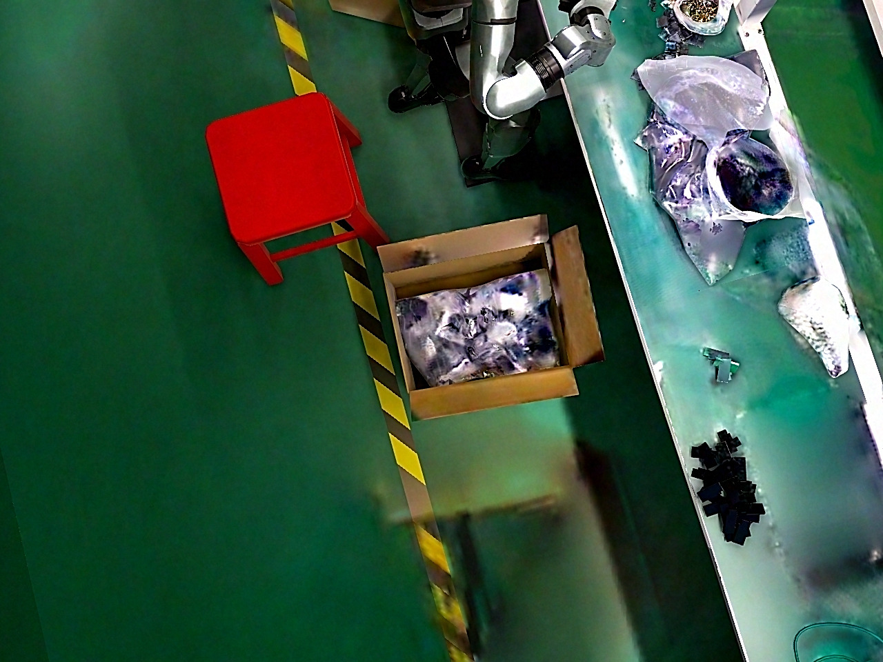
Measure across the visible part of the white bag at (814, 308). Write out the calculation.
Real span ≈ 14.3 cm
Edges: (795, 284), (849, 350)
Span in the image = √((849 − 795)² + (350 − 284)²) = 85 px
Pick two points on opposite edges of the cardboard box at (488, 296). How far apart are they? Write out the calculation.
Real span ≈ 41.5 cm
Edges: (475, 227), (511, 405)
Span in the image = √((511 − 475)² + (405 − 227)²) = 182 px
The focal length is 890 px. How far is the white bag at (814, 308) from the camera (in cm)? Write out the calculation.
Depth = focal length × real span ÷ span in the image = 890 × 14.3 ÷ 85 = 149.7 cm
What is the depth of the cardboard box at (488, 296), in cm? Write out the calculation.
Depth = focal length × real span ÷ span in the image = 890 × 41.5 ÷ 182 = 202.9 cm
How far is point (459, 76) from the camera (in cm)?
165.8
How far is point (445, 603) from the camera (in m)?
2.253
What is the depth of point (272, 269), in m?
2.221
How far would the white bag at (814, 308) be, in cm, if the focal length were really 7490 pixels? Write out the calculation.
Depth = focal length × real span ÷ span in the image = 7490 × 14.3 ÷ 85 = 1260.1 cm
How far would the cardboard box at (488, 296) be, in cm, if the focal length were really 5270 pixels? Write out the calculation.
Depth = focal length × real span ÷ span in the image = 5270 × 41.5 ÷ 182 = 1201.7 cm
